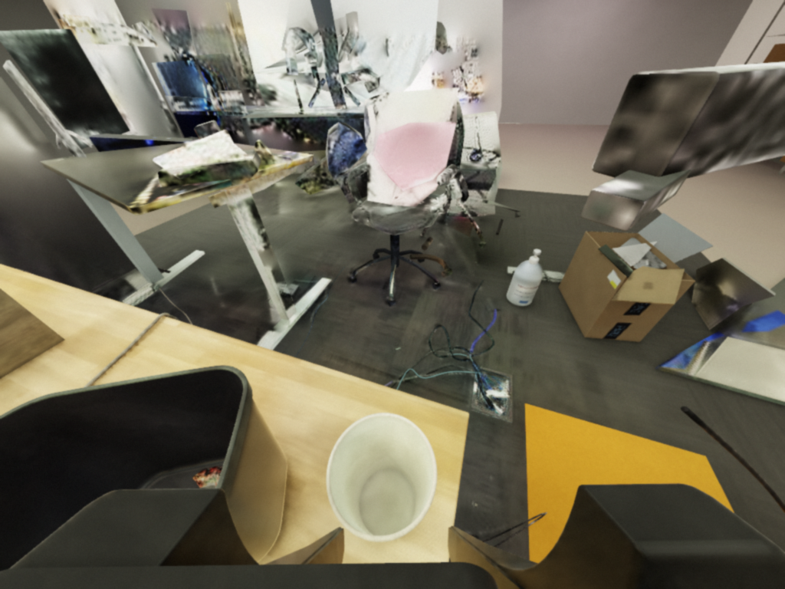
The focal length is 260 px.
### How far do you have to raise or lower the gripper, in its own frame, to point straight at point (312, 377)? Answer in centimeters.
down: 6

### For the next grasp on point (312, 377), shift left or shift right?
left

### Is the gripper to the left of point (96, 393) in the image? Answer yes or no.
No

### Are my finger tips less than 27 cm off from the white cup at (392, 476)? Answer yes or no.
Yes

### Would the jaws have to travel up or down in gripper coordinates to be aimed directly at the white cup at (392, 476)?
down

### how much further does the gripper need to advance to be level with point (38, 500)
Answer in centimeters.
8

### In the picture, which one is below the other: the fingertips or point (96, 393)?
The fingertips

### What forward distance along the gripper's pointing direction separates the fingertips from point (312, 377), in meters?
0.28

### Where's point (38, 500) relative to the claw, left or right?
left

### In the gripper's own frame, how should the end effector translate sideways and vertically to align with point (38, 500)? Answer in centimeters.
left: 29 and down: 7

